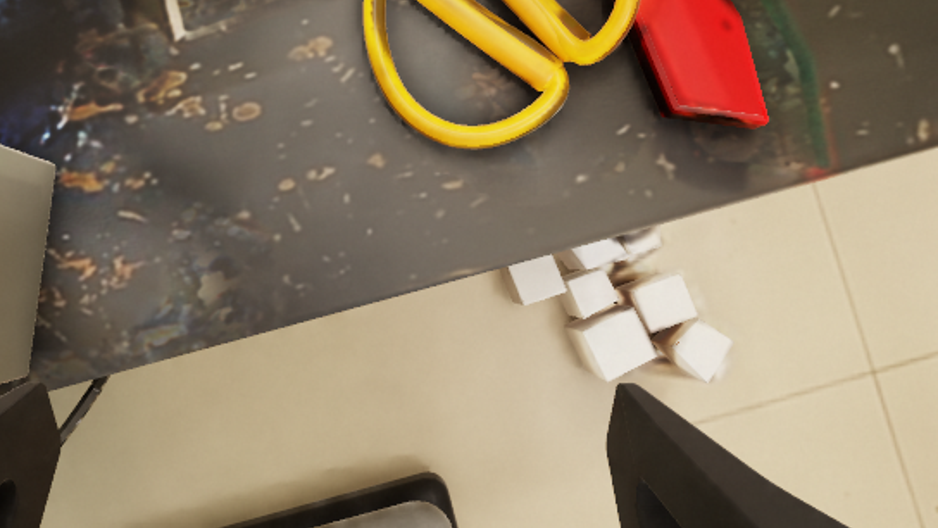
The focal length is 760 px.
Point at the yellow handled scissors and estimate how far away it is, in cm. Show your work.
Location: (514, 45)
Edge pixels: (364, 28), (630, 28)
Apparent size = 630 - 364 = 266 px
Actual size: about 9.6 cm
Depth = focal length * actual size / apparent size = 760 * 9.6 / 266 = 27.4 cm
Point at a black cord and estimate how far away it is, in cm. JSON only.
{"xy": [69, 425], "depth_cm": 29.9}
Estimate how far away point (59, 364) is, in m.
0.286
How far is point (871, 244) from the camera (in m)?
1.010
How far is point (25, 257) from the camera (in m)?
0.270
